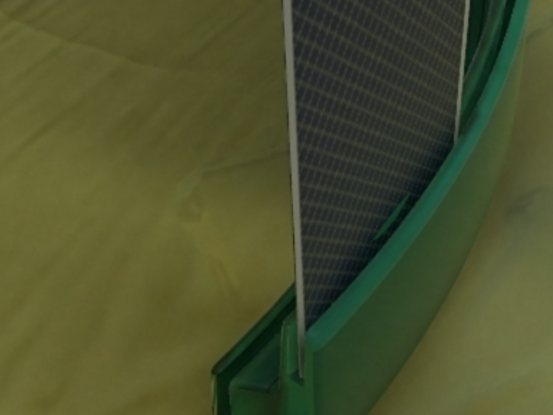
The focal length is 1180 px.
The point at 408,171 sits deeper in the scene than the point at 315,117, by 4.6 cm.
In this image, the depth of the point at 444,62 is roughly 22.0 cm.
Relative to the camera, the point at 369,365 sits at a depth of 22.9 cm.
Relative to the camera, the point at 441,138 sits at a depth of 23.4 cm.
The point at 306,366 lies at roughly 21.0 cm from the camera.
